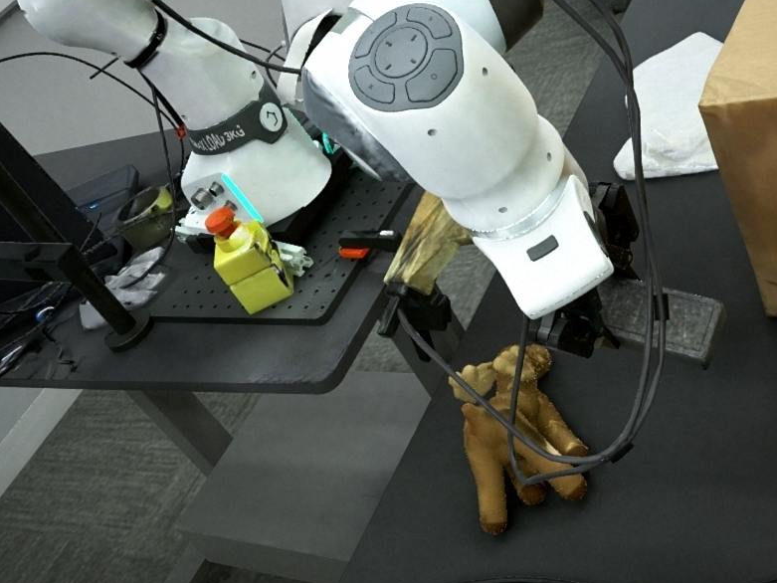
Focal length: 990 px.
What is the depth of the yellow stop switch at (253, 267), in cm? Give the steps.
Real span ≈ 12.8 cm
Edges: (213, 212), (278, 301)
Span in pixels = √((278 - 213)² + (301 - 212)²) = 110 px
Distance from the camera = focal length × real span / span in pixels = 990 × 12.8 / 110 = 115.2 cm
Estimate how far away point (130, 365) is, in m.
1.243
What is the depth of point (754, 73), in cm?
82.8
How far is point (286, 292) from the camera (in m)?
1.168
